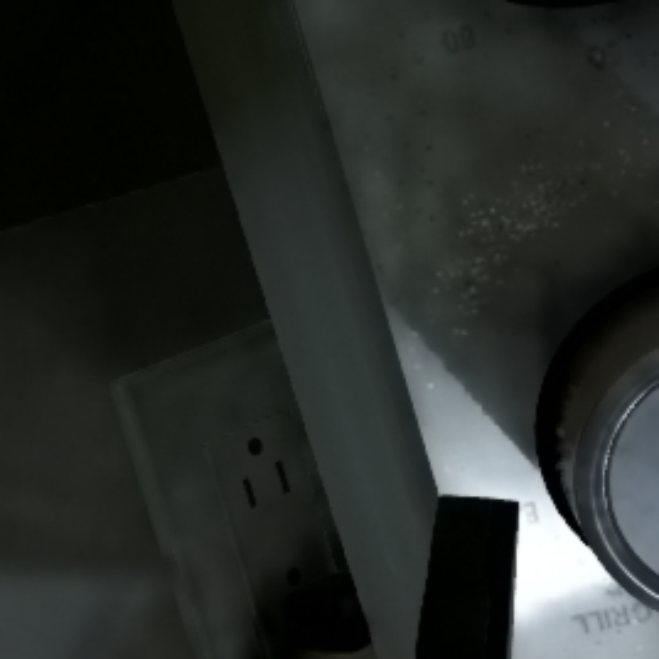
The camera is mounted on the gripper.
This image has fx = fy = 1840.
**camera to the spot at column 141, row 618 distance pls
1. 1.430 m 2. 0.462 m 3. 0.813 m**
2

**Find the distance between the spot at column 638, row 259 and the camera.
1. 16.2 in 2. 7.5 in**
2

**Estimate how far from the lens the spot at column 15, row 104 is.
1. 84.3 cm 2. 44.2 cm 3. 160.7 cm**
2

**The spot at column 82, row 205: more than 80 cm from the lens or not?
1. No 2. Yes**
1

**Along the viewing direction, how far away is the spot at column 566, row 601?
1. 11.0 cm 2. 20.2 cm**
2

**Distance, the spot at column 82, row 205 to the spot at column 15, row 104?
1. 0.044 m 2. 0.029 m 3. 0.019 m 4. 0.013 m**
2

